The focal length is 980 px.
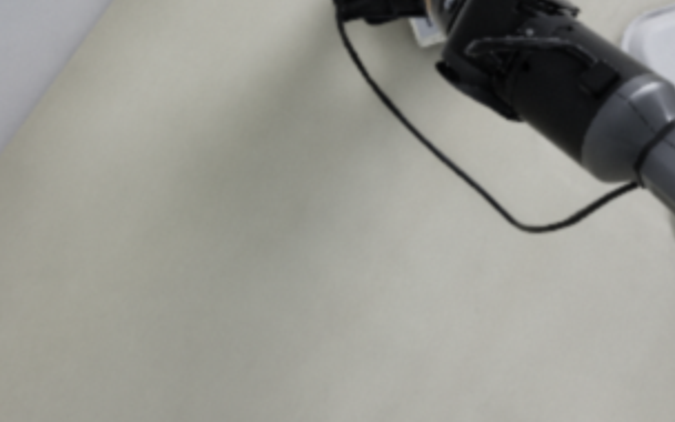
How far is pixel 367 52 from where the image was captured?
721mm

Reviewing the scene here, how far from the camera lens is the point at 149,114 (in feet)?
2.40

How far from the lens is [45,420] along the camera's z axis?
715 mm

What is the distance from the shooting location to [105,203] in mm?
727

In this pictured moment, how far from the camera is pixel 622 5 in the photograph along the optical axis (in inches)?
27.84

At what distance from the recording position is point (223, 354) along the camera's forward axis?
70.9 centimetres

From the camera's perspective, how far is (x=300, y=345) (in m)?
0.70

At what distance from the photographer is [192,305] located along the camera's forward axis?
2.342ft

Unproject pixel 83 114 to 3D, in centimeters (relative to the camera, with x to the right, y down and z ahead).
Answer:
(-18.7, -7.2, 73.5)

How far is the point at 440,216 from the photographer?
27.73 inches

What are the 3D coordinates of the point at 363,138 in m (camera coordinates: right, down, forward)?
(0.019, -0.053, 0.715)

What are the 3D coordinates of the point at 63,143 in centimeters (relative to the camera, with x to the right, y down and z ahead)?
(-20.0, -5.1, 73.4)
